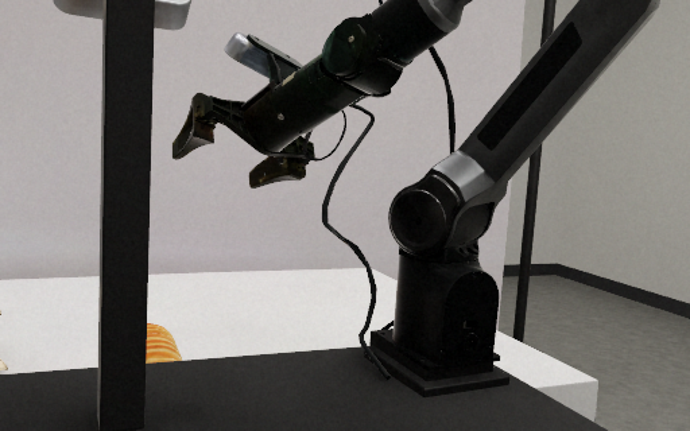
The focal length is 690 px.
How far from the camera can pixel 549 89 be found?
54.0 cm

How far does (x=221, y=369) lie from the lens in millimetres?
609

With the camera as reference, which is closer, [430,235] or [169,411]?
[169,411]

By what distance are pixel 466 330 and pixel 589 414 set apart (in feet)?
1.231

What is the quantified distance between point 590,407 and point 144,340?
614 millimetres

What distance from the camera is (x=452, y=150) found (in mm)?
653

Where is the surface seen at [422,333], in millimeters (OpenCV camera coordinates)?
(68, 103, 602)

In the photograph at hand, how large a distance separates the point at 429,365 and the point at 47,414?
29.8cm

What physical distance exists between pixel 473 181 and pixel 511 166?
0.111 feet

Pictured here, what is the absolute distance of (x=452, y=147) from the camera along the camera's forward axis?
0.653m

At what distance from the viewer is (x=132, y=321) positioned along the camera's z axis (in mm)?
470

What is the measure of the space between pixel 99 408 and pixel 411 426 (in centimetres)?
22.5

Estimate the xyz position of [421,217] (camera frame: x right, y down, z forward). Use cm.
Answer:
(6.5, 0.2, 58.4)

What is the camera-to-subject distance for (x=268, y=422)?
0.508 metres

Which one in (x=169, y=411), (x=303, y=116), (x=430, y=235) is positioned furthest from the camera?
(x=303, y=116)

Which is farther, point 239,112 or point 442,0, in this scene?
point 239,112

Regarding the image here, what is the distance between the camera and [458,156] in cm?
58.2

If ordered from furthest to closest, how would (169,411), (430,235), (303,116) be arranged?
(303,116), (430,235), (169,411)

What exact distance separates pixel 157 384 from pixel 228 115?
0.917 ft

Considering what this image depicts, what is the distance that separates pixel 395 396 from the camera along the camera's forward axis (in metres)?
0.571

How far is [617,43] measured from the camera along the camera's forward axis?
0.515m

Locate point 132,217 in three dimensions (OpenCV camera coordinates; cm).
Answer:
(-14.2, 0.1, 46.0)

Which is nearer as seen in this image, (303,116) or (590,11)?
(590,11)
